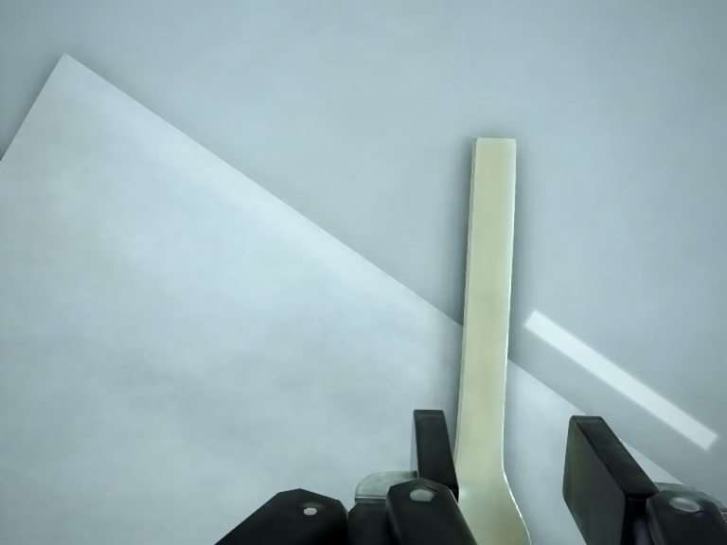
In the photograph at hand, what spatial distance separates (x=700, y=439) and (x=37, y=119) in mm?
213

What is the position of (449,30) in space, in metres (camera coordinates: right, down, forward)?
(0.023, -0.065, 0.186)

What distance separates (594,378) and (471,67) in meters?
0.097

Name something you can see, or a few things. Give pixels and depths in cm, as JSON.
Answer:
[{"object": "cream spoon", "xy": [479, 507], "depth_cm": 20.2}]

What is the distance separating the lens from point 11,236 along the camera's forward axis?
0.194m

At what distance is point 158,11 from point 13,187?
0.208ft

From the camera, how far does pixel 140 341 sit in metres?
0.199

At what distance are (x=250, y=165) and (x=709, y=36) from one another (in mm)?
130

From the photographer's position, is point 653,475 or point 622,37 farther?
point 653,475

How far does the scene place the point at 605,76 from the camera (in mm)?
187

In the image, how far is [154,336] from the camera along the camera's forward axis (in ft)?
0.653

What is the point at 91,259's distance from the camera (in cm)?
19.5

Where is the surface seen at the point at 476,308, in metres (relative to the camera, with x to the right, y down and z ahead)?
(0.031, 0.010, 0.190)

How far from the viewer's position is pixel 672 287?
19.8 centimetres

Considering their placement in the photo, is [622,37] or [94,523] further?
[94,523]

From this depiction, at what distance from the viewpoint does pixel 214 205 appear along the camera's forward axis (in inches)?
7.55

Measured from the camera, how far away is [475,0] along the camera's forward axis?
0.604 feet
